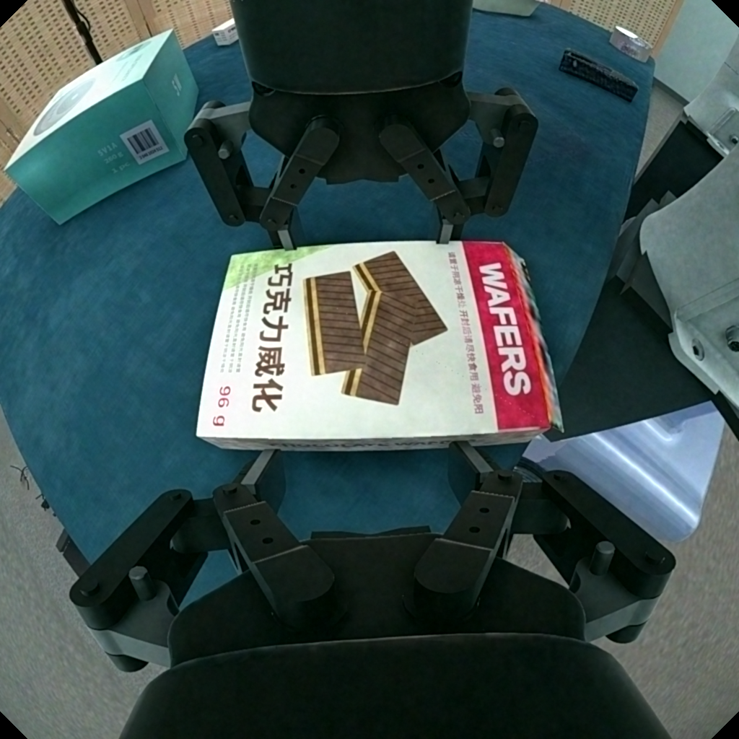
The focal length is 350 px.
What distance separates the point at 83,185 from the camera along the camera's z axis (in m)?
0.211

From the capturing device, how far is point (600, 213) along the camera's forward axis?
0.715 feet

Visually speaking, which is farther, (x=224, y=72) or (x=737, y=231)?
(x=224, y=72)

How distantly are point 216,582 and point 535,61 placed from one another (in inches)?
25.45

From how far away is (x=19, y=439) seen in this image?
0.566 feet

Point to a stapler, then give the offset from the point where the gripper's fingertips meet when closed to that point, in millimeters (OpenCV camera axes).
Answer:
(577, 60), offset (282, -459, 122)

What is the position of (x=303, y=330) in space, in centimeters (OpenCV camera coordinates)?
(-3.0, -1.8, 15.4)

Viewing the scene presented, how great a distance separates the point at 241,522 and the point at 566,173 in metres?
0.325

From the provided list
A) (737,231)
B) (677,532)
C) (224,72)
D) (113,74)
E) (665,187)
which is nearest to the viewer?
(737,231)

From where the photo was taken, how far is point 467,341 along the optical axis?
0.486ft

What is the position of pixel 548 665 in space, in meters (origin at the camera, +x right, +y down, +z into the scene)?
(0.016, 0.026, 0.020)

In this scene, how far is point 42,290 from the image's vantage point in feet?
0.691

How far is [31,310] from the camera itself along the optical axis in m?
0.205

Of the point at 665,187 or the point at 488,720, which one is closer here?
the point at 488,720

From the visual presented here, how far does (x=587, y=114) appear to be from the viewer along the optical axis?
266mm

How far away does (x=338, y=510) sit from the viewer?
6.43 inches

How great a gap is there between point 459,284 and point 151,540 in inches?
6.30

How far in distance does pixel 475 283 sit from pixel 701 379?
0.195 meters
